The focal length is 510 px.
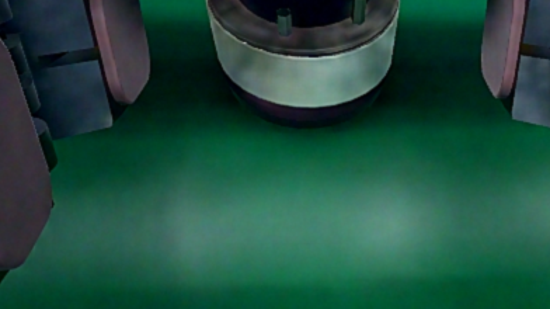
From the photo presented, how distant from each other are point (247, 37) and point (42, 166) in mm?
91

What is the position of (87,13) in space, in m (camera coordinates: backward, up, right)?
(-0.114, 0.028, -0.037)

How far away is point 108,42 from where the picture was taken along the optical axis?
0.118m

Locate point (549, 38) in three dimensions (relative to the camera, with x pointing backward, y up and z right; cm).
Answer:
(-10.1, 2.5, 5.8)

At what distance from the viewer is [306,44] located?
0.160m

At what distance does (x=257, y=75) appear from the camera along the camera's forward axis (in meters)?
0.173

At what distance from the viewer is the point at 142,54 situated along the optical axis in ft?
0.466

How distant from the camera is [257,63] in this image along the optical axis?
16.8cm

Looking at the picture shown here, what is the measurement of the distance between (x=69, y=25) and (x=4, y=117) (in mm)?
42

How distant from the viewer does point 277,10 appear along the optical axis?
16.0cm

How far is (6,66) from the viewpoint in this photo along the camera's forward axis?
0.257 ft

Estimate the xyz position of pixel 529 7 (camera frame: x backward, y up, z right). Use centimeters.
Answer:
(-10.2, 3.1, 5.4)

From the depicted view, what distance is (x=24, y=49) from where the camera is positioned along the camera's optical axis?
109mm

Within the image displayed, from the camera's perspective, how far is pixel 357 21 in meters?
0.162
